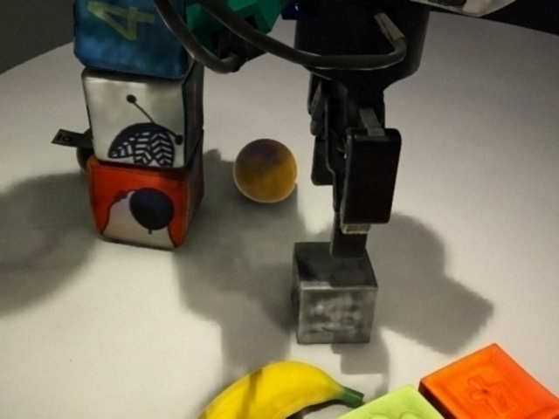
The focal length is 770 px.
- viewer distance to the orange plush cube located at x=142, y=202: 61.6 centimeters
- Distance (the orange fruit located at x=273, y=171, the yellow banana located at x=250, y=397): 25.2 centimeters
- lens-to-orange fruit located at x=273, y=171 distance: 68.1 centimeters
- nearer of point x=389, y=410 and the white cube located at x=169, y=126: point x=389, y=410
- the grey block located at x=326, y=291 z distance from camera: 54.0 centimeters
